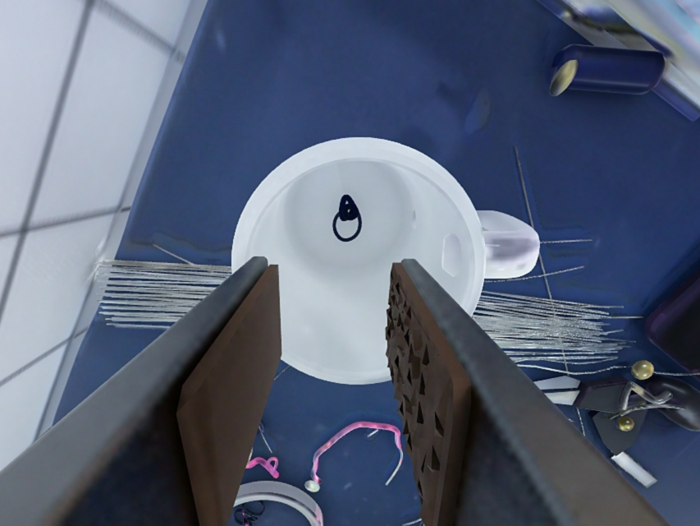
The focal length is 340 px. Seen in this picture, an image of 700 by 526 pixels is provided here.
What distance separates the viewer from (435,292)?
0.06 m

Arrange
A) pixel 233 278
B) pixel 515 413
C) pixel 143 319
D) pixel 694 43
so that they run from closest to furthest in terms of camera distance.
pixel 515 413 → pixel 233 278 → pixel 694 43 → pixel 143 319

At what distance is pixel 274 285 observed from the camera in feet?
0.25

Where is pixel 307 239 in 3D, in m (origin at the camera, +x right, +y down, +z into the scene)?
(-0.026, -0.015, 0.208)

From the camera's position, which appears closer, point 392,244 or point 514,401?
point 514,401

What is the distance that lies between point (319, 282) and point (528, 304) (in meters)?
0.14

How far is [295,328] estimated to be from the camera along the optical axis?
0.401ft

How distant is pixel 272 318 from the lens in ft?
0.25

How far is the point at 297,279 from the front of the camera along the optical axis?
168mm

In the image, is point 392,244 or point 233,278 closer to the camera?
point 233,278

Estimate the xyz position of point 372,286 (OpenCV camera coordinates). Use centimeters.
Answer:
(1.2, 1.3, 18.8)

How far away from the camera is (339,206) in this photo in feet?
0.65

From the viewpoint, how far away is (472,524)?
36 millimetres

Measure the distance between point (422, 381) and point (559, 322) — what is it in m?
0.23

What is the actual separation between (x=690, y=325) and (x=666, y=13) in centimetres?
18.5

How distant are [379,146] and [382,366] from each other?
69mm

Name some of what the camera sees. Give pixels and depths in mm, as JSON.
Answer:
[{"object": "white ring", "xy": [251, 488], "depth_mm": 258}, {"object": "pink wire", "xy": [315, 486], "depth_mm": 262}, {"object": "small dark cylinder", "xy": [579, 71], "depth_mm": 179}]

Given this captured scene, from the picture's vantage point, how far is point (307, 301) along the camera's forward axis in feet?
0.49
